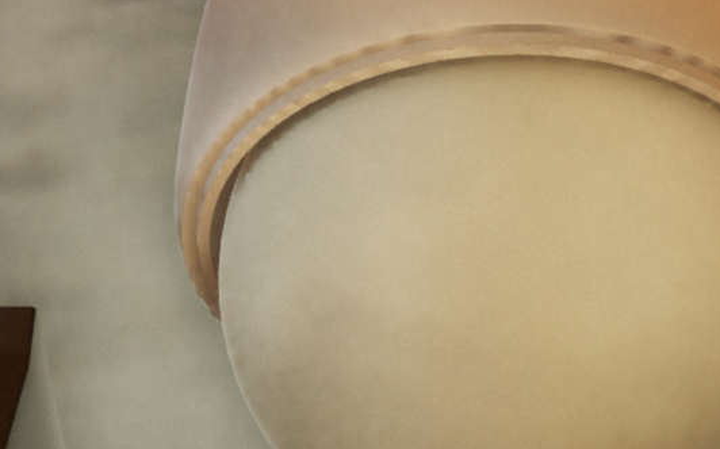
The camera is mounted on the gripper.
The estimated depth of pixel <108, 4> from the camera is 16.6cm.
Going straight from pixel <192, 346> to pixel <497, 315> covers 6.1cm.
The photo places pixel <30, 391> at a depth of 8.0cm.
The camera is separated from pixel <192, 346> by 13.6cm.
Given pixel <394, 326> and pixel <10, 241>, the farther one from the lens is pixel <10, 241>.
